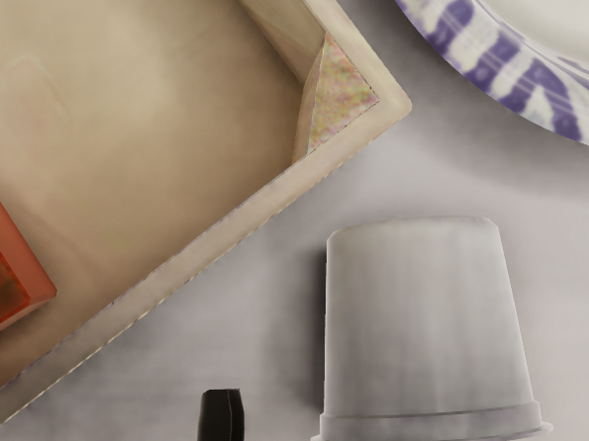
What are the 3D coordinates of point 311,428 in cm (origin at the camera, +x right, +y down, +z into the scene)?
(0.4, 5.0, 21.8)

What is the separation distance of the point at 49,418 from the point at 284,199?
0.312 feet

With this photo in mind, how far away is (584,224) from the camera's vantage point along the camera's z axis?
222 millimetres

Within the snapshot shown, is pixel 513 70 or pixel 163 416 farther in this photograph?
pixel 163 416

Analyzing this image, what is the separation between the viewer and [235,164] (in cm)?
21.3

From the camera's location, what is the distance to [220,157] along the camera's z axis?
213 millimetres

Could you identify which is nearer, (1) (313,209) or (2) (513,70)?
(2) (513,70)

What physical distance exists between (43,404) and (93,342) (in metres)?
0.069

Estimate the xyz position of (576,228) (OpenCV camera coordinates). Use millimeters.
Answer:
(69, 2, 222)

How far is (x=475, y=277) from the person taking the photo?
0.596 ft

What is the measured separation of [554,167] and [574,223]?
0.048 ft

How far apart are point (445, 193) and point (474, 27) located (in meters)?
0.049

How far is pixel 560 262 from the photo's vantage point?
0.222 m

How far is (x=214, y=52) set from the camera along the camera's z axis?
21.3 centimetres

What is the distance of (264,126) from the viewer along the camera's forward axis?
0.701ft

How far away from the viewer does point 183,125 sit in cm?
21.3

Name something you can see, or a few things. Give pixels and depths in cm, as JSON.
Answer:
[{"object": "small white cup", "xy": [435, 315], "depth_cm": 17.7}]
